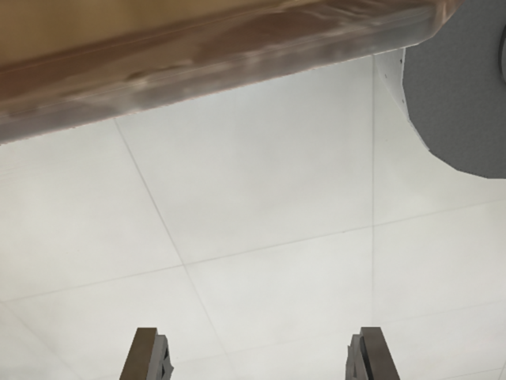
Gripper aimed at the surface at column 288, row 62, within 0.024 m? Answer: No
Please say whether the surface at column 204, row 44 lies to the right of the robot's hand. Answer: No
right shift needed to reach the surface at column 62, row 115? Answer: No
